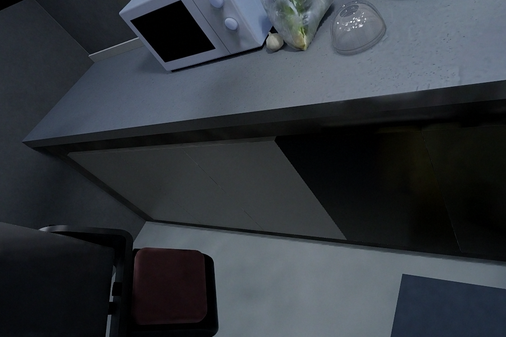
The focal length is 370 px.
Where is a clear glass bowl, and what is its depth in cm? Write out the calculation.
Location: (355, 30)
Endpoints: (331, 38), (378, 11)
Size in pixels = √((378 - 331)² + (38 - 11)²) = 54 px
True size ≈ 11.9 cm
Distance from the camera = focal length × true size / size in pixels = 370 × 11.9 / 54 = 81.5 cm
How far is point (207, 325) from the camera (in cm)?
10.7
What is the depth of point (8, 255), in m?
0.089
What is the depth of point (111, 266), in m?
0.107
